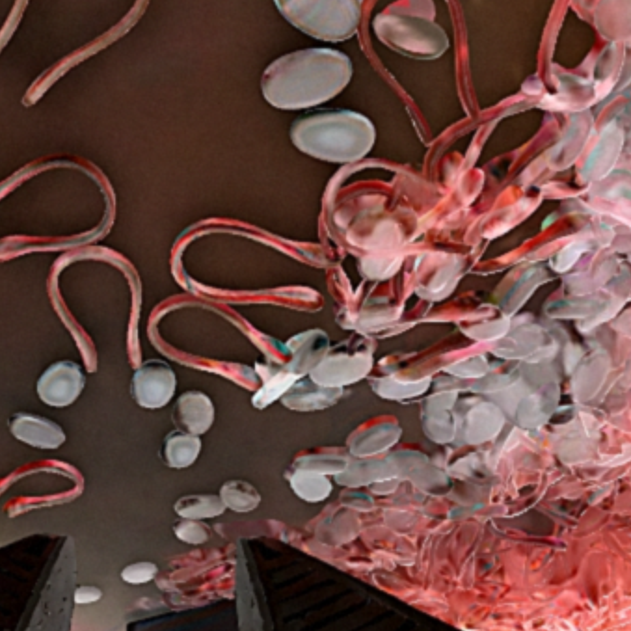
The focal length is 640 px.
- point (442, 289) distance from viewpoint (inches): 6
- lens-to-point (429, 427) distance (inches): 8
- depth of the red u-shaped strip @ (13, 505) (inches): 8
